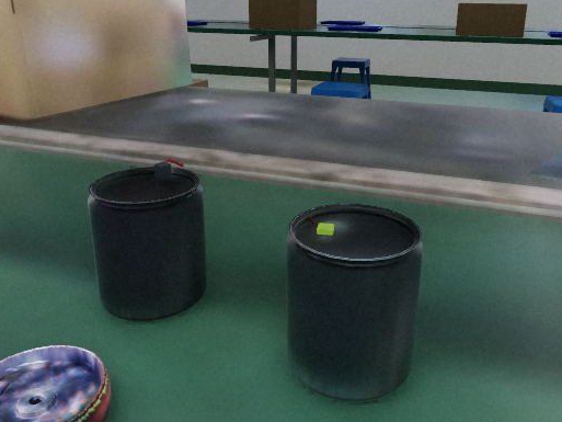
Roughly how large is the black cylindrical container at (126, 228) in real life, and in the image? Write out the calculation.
Physical span ≈ 9.8 cm
Edge pixels: (141, 167), (159, 319)
Apparent span = √((159 − 141)² + (319 − 167)²) = 153 px
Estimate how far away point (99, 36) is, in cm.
88.0
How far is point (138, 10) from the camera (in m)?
0.96
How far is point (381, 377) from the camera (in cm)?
24.0
